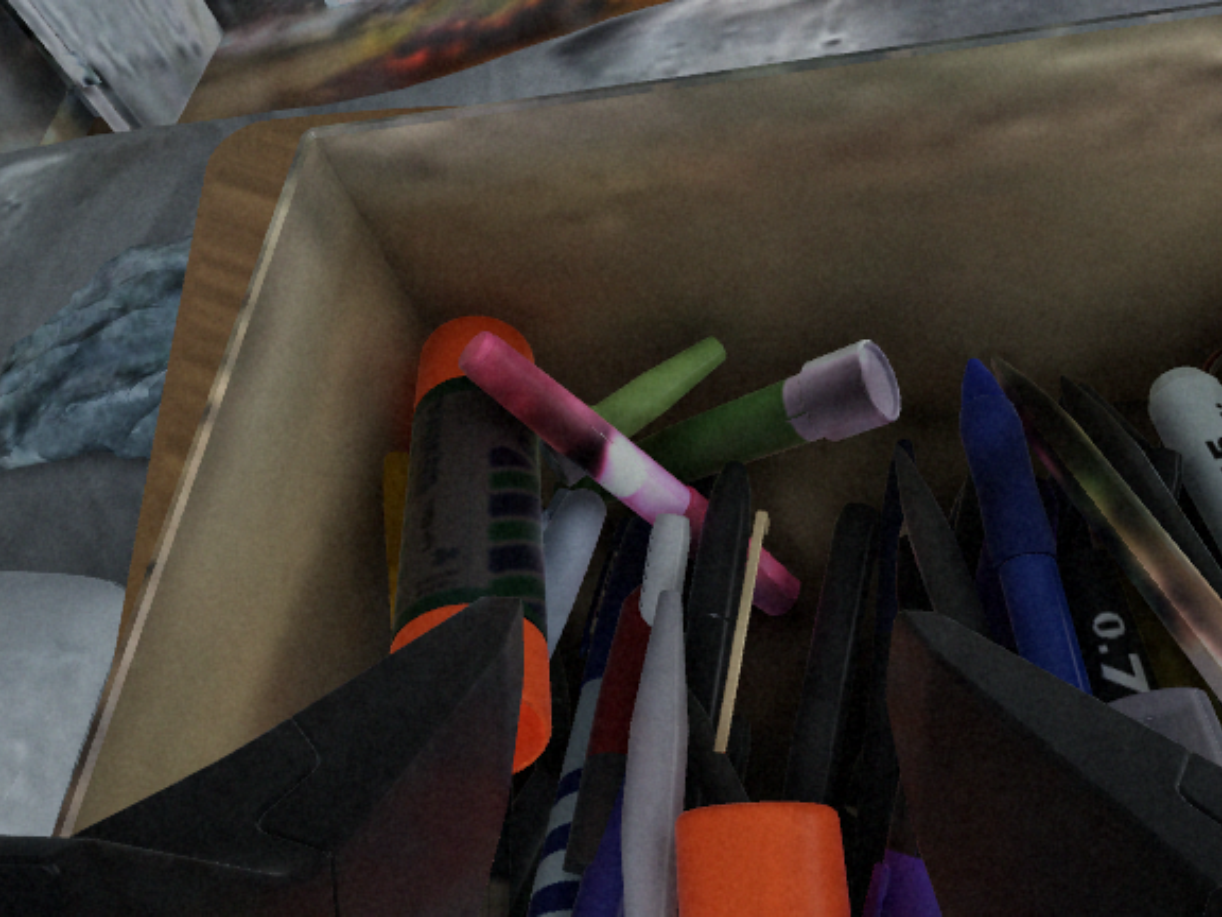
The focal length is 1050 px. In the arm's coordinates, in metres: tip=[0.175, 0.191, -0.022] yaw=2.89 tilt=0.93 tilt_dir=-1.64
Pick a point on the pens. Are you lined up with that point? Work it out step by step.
Pens: pixel (860, 402)
Spot straight below the gripper: (772, 807)
Gap right in the image: about 0.019 m
Gap up in the image: about 0.076 m
Image right, in the arm's axes = (cos(yaw), sin(yaw)) = (cos(2.89), sin(2.89)) = (-0.969, 0.249)
Image up, in the arm's axes = (-sin(yaw), cos(yaw)) = (-0.249, -0.969)
Move = gap right * image right + gap up * image up = 0.019 * (-0.969, 0.249) + 0.076 * (-0.249, -0.969) = (-0.037, -0.069) m
Goal = tip + move = (0.175, 0.191) + (-0.037, -0.069) = (0.138, 0.122) m
Length of the move = sqrt((-0.037)^2 + (-0.069)^2) = 0.078 m
Lined up (within 0.02 m)? 0.078 >= 0.02, so no
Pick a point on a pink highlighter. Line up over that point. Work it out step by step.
Pink highlighter: pixel (527, 393)
Spot straight below the gripper: (772, 807)
Gap right in the image: about -0.041 m
Gap up in the image: about 0.073 m
Image right, in the arm's axes = (cos(yaw), sin(yaw)) = (cos(2.89), sin(2.89)) = (-0.969, 0.249)
Image up, in the arm's axes = (-sin(yaw), cos(yaw)) = (-0.249, -0.969)
Move = gap right * image right + gap up * image up = -0.041 * (-0.969, 0.249) + 0.073 * (-0.249, -0.969) = (0.022, -0.081) m
Goal = tip + move = (0.175, 0.191) + (0.022, -0.081) = (0.197, 0.110) m
Length of the move = sqrt(0.022^2 + (-0.081)^2) = 0.084 m
Lined up before the move (within 0.02 m)? 0.084 >= 0.02, so no
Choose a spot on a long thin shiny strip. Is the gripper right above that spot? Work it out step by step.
Long thin shiny strip: pixel (1216, 646)
Spot straight below the gripper: (772, 807)
Gap right in the image: about 0.065 m
Gap up in the image: about 0.020 m
Image right, in the arm's axes = (cos(yaw), sin(yaw)) = (cos(2.89), sin(2.89)) = (-0.969, 0.249)
Image up, in the arm's axes = (-sin(yaw), cos(yaw)) = (-0.249, -0.969)
Move = gap right * image right + gap up * image up = 0.065 * (-0.969, 0.249) + 0.020 * (-0.249, -0.969) = (-0.068, -0.003) m
Goal = tip + move = (0.175, 0.191) + (-0.068, -0.003) = (0.107, 0.188) m
Length of the move = sqrt((-0.068)^2 + (-0.003)^2) = 0.068 m
Lined up (within 0.02 m)? 0.068 >= 0.02, so no
